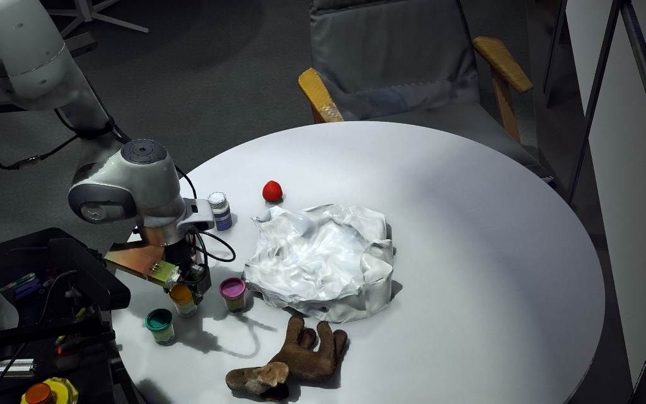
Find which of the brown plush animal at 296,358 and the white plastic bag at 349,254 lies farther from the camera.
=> white plastic bag
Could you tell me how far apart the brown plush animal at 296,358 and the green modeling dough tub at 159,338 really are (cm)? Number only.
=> 27
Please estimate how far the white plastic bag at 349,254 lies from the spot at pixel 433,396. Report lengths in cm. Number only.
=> 37
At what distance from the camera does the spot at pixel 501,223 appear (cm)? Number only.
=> 150
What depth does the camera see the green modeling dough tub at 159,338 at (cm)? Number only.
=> 128
